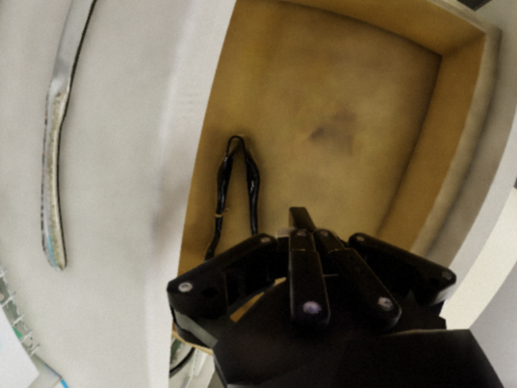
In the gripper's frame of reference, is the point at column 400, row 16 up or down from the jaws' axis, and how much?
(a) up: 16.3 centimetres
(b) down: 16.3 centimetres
a
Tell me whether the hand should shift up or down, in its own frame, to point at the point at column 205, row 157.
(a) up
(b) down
a
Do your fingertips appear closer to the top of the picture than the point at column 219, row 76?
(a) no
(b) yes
a
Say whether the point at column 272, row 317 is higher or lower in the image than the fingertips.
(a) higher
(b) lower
b
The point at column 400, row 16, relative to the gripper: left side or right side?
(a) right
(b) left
a
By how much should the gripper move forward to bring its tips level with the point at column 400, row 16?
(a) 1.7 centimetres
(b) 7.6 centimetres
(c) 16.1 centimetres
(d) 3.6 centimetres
d
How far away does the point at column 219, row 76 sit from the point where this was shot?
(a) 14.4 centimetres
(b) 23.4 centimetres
b
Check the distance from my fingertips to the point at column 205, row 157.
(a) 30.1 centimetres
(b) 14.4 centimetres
b
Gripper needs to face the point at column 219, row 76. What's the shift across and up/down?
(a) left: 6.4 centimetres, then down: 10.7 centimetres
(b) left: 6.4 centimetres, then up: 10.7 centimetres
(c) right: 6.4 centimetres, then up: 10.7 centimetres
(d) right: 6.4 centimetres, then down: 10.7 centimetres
b
